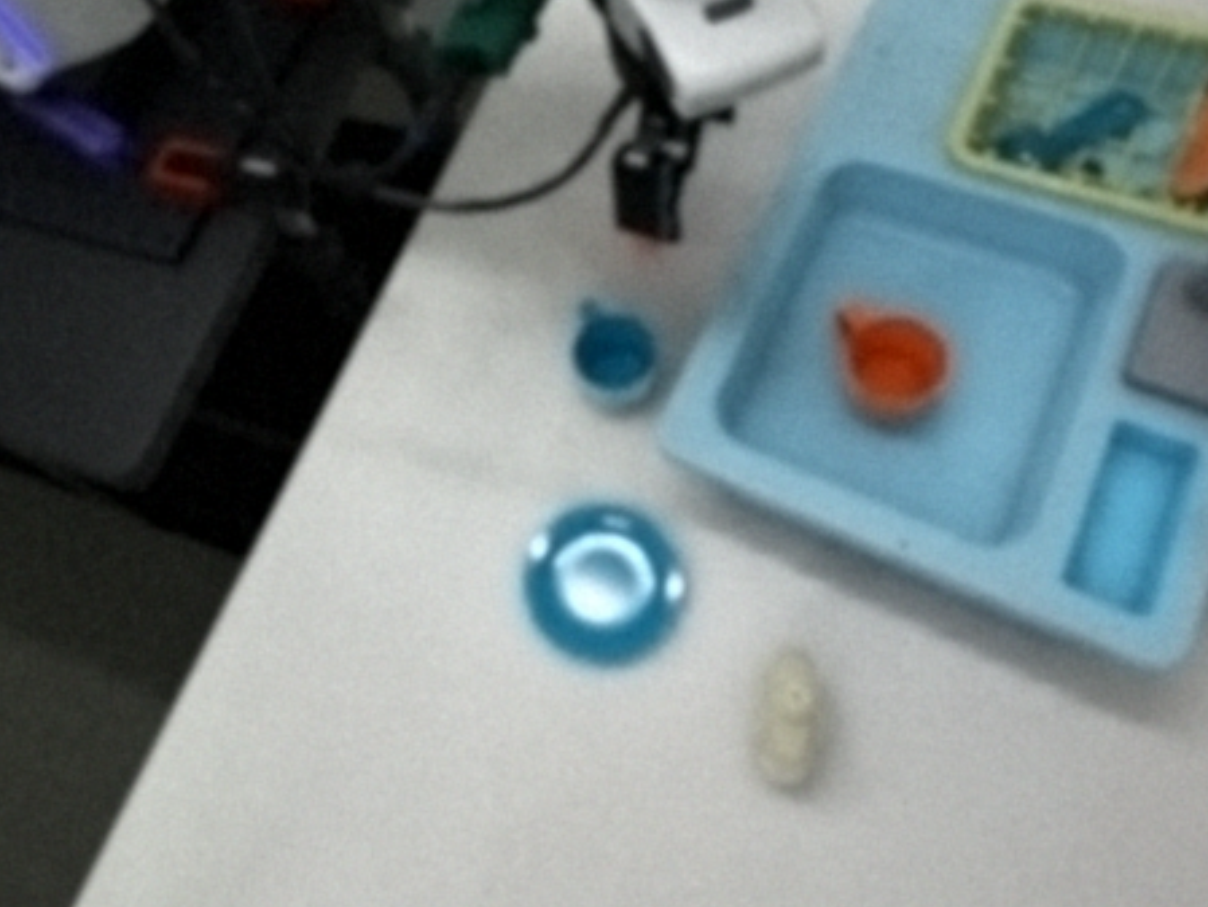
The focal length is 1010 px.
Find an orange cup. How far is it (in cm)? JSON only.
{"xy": [894, 367], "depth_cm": 61.7}
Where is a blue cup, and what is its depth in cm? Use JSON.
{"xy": [620, 380], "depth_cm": 68.9}
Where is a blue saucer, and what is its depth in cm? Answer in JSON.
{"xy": [604, 593], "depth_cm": 62.7}
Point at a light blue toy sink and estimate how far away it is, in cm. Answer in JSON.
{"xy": [1117, 464], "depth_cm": 54.6}
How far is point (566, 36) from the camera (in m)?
0.844
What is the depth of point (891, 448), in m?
0.598
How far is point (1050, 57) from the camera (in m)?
0.685
